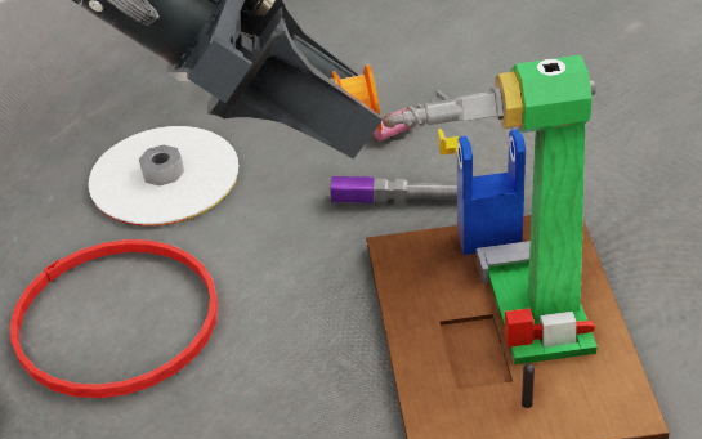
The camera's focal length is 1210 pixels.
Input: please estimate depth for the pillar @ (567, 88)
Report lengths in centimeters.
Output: about 58.5cm
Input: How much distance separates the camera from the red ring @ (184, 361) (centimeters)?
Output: about 69.6cm
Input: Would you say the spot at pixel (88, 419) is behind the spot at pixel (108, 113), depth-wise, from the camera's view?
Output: no
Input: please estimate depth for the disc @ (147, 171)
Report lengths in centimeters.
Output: about 81.5cm
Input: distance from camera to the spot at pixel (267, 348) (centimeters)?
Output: about 70.6cm
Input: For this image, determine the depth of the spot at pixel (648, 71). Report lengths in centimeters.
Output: about 88.1cm
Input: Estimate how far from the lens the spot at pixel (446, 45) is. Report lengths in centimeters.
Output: about 92.6cm
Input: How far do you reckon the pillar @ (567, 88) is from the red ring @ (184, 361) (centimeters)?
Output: about 26.9cm
